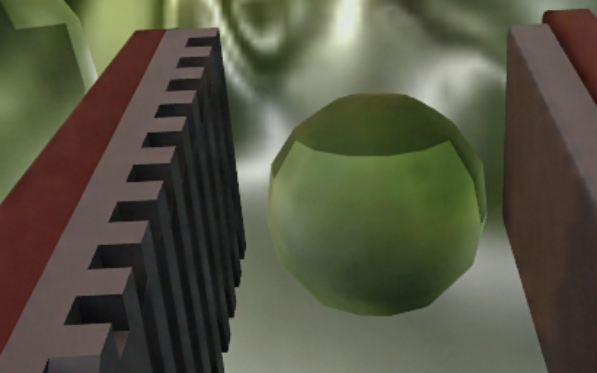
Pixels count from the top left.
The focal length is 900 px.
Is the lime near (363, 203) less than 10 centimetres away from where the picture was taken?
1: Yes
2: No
1
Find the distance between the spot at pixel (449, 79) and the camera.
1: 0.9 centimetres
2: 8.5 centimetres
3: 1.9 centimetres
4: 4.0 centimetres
2
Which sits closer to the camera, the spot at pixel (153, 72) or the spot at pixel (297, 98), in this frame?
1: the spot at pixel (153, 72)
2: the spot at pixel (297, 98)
1
